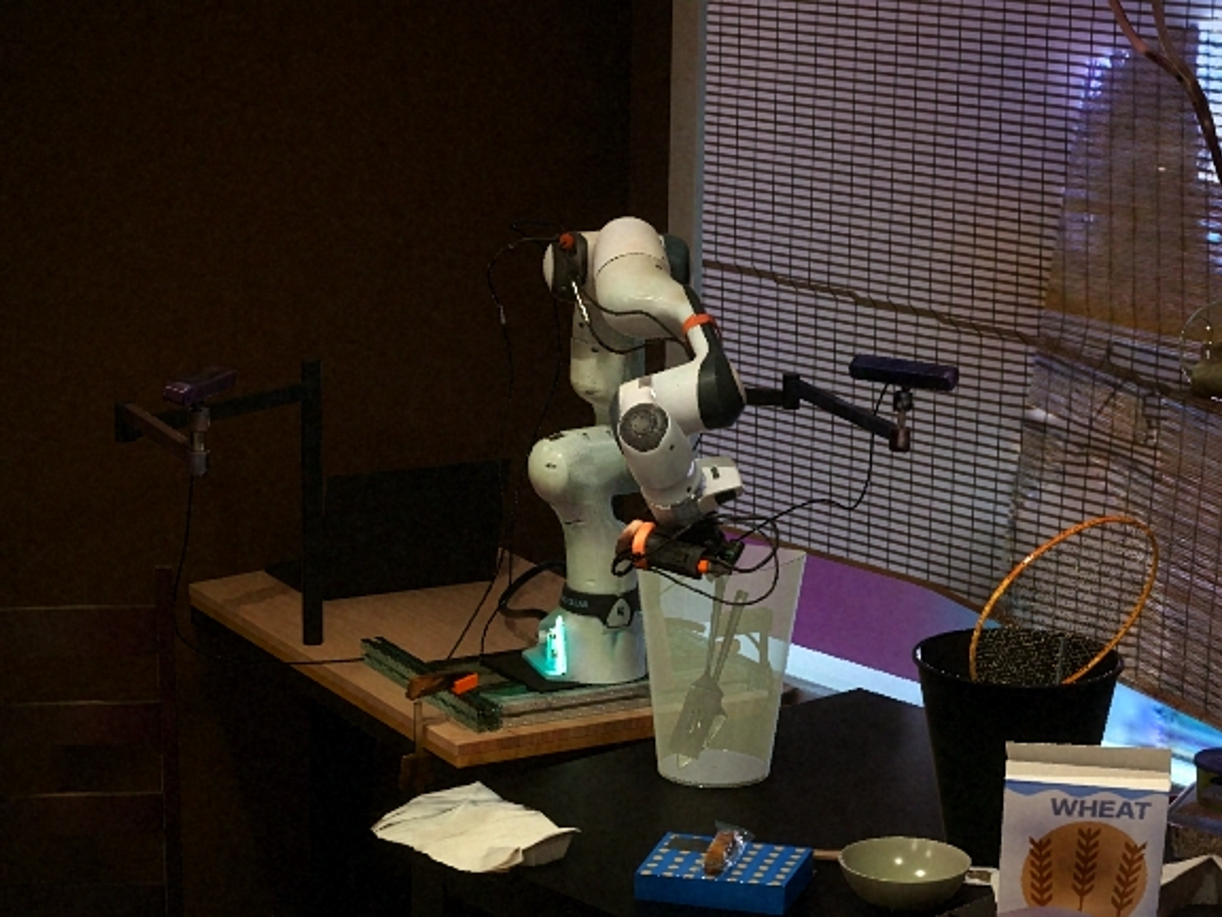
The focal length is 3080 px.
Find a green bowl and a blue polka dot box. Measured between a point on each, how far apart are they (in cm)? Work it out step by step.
Green bowl: at (913, 864), depth ≈ 394.2 cm
Blue polka dot box: at (671, 879), depth ≈ 385.2 cm
Offset in the image plane ≈ 30.5 cm
Depth offset = 394.2 - 385.2 = 9.0 cm
Distance = √(offset in the image plane² + depth offset²) = √(30.5² + 9.0²) = 31.8 cm
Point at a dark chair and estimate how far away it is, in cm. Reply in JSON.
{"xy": [117, 814], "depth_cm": 427.7}
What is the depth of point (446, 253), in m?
5.64
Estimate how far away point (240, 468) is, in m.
5.39
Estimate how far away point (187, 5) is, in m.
5.16
